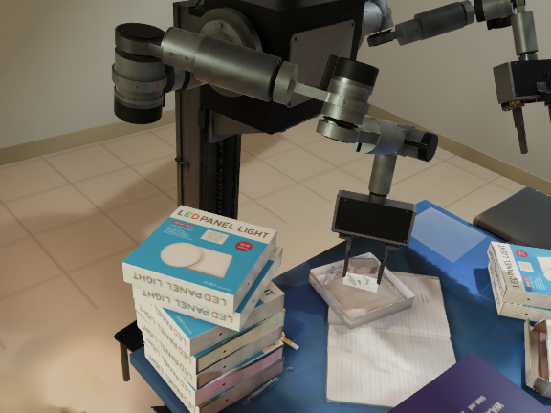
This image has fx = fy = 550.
Query: Depth estimate for the translucent plastic sheet at (455, 236), please. Give it in millimetres.
Result: 1353 mm
Query: Depth estimate for the box at (268, 326), please. Give it in millimetres.
Result: 903 mm
Query: Depth estimate for pixel (229, 208), please. Give it in millimetres.
Result: 1514 mm
Query: Depth estimate for pixel (174, 17), please. Give it in millimetres.
Result: 1237 mm
